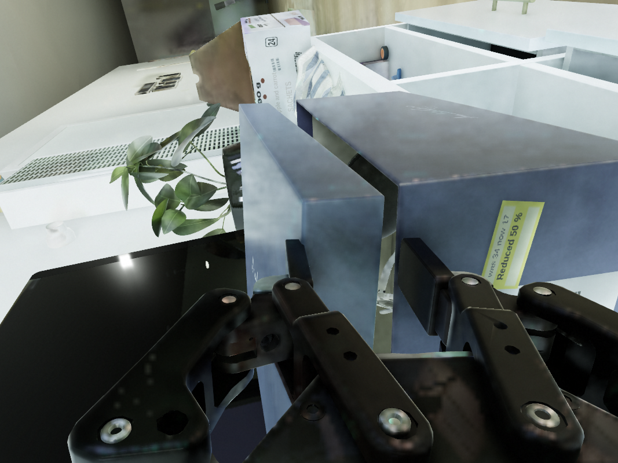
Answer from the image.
Q1. The potted plant at pixel <165, 215> — depth?
A1. 914 mm

Q2. Say how far the spot at pixel <89, 169> is from the potted plant at pixel <165, 215>.
A2. 799 mm

Q3. Of the spot at pixel <368, 132> and the spot at pixel <580, 39>, which one is farther from the camera?
A3. the spot at pixel <580, 39>

Q4. In this picture, how far from the camera is the spot at pixel <180, 428>?
A4. 76 mm

Q5. Find the distance between the spot at pixel <198, 162> and the camera.
A5. 1530 mm

